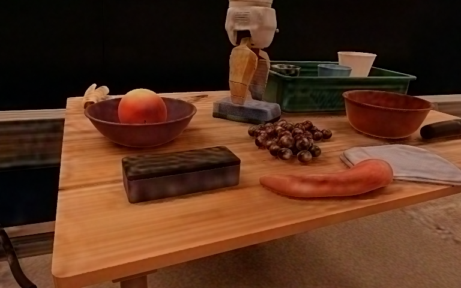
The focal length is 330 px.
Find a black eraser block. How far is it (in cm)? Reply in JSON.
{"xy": [158, 176], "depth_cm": 34.1}
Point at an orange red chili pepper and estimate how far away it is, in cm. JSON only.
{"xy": [374, 168], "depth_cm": 37.6}
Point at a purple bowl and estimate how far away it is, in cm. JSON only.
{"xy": [136, 132], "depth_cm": 44.4}
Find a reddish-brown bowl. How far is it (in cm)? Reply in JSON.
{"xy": [374, 115], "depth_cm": 54.3}
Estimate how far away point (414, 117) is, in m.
0.53
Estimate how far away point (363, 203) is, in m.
0.36
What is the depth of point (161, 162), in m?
0.36
